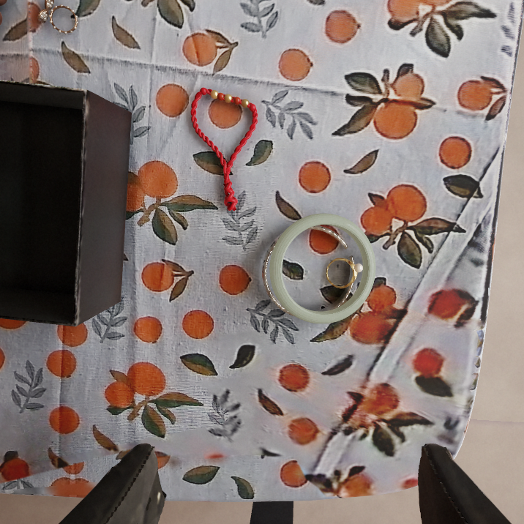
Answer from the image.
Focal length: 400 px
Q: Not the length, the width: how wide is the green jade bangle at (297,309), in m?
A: 0.073 m
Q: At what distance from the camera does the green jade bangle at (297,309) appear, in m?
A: 0.258 m
